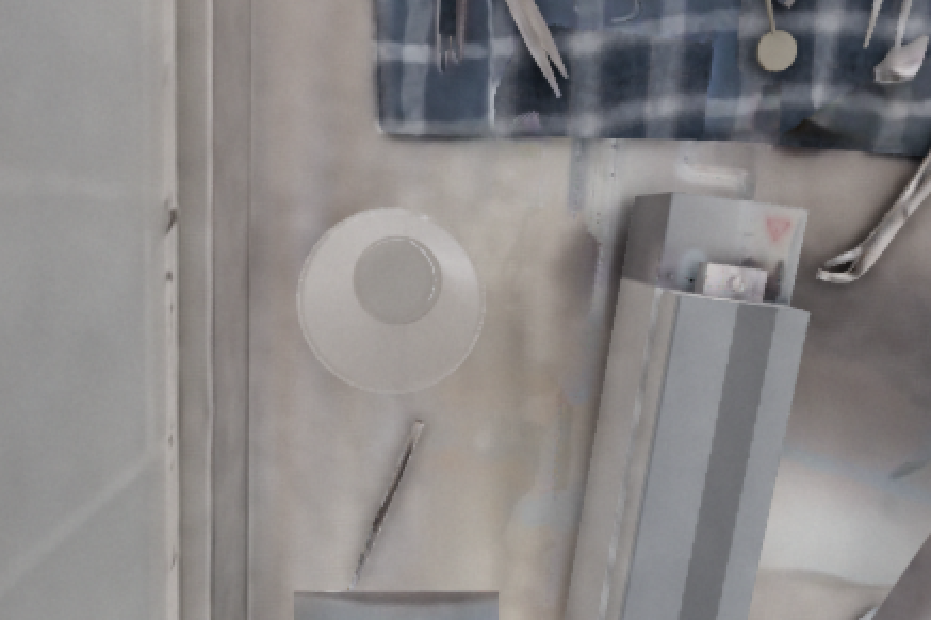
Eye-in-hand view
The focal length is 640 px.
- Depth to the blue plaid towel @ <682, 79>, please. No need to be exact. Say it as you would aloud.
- thirty-one centimetres
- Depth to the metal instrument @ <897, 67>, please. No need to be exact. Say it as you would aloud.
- thirty centimetres
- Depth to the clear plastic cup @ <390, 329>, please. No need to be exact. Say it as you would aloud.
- thirty-two centimetres
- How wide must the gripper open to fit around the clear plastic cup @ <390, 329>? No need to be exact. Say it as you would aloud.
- seven centimetres
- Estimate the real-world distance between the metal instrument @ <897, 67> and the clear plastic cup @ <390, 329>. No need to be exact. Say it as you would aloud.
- twenty-seven centimetres
